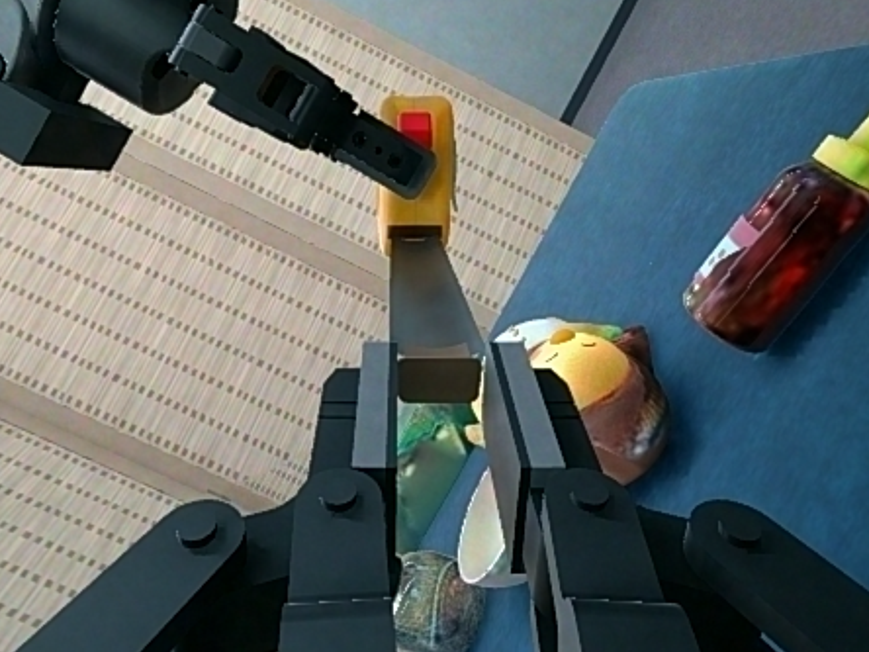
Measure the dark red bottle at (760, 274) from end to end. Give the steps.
Real size ≈ 11.7 cm
Endpoints: (711, 334), (844, 176)
Size in the image = √((844 - 711)² + (334 - 176)²) = 207 px
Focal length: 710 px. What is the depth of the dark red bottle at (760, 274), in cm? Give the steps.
Depth = focal length × real size / size in the image = 710 × 11.7 / 207 = 40.1 cm
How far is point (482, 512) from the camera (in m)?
0.664
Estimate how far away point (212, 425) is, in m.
1.222
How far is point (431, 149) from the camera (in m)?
0.292
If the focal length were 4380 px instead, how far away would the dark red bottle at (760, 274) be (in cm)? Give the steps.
Depth = focal length × real size / size in the image = 4380 × 11.7 / 207 = 247.6 cm
